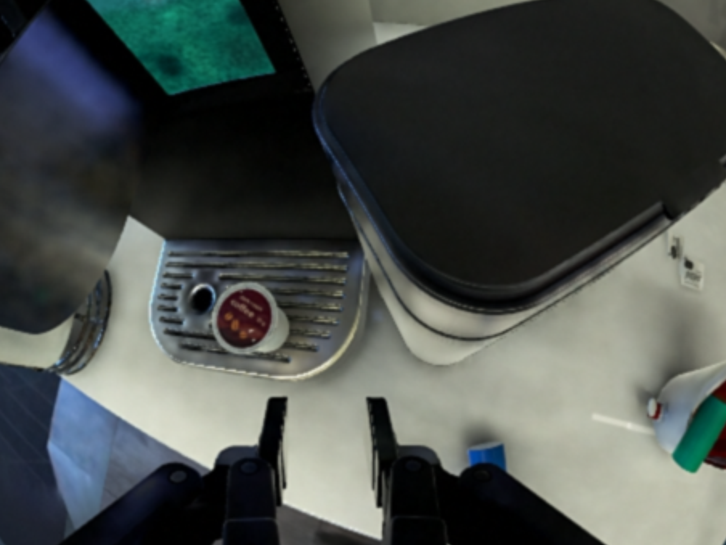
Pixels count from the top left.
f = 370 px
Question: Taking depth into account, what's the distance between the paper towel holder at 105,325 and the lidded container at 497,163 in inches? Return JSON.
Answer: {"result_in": 17.0}

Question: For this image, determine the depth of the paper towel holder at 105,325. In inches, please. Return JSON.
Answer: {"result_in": 14.1}

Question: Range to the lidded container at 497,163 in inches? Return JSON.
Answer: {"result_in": 4.4}

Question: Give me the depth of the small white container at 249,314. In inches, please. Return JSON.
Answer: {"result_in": 9.6}

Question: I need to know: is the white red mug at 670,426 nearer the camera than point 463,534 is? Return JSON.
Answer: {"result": false}

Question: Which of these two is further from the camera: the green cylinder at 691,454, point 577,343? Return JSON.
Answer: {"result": "point 577,343"}

